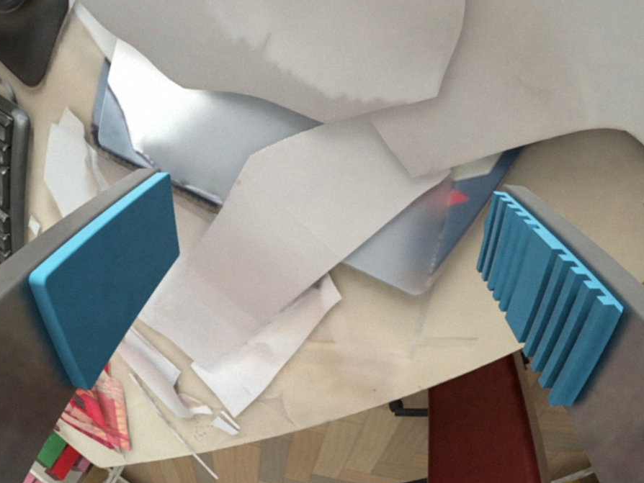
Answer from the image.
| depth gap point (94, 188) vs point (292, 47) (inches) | 2.7 |
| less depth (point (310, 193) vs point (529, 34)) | point (529, 34) |
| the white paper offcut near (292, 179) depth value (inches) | 7.1 |
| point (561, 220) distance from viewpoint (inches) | 2.5 |
